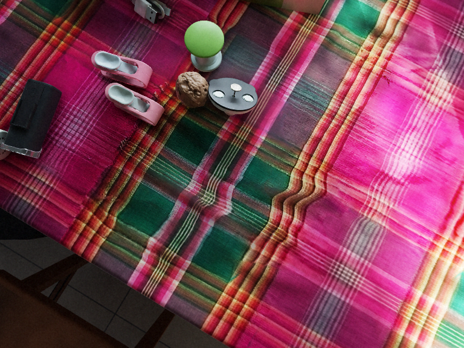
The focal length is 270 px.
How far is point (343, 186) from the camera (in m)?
0.25
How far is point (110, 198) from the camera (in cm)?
24.6
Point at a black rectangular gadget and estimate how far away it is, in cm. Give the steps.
Pixel: (33, 132)
Opposite edges: (19, 153), (44, 82)
Apparent size = √((44 − 19)² + (153 − 82)²) = 75 px
Real size ≈ 6.6 cm
Distance = focal length × real size ÷ apparent size = 270 × 6.6 ÷ 75 = 23.8 cm
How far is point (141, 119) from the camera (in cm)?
25.4
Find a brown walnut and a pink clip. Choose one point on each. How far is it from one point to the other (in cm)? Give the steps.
Brown walnut: at (187, 84), depth ≈ 23.1 cm
Pink clip: at (119, 71), depth ≈ 24.5 cm
Offset across the image ≈ 6.7 cm
Depth offset = 24.5 − 23.1 = 1.4 cm
Total distance = √(offset across the image² + depth offset²) = √(6.7² + 1.4²) = 6.8 cm
